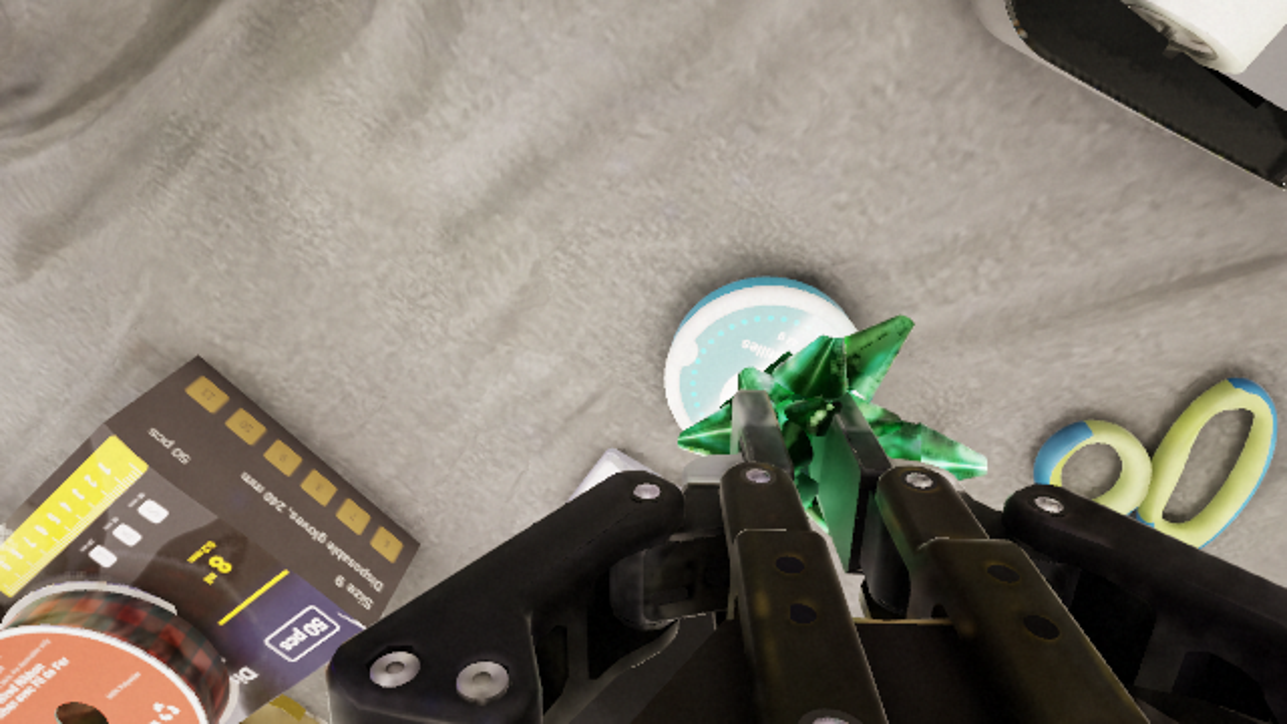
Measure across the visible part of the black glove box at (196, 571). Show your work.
Actual size ≈ 12.8 cm
Opposite edges: (66, 460), (314, 671)
Size in pixels = √((314 - 66)² + (671 - 460)²) = 326 px
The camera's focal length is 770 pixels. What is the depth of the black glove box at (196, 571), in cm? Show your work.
Depth = focal length · actual size / size in pixels = 770 · 12.8 / 326 = 30.2 cm
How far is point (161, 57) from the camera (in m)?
0.272
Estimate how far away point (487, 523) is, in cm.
35.8
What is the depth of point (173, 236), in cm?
30.3
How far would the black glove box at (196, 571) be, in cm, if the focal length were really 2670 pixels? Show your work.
Depth = focal length · actual size / size in pixels = 2670 · 12.8 / 326 = 104.8 cm
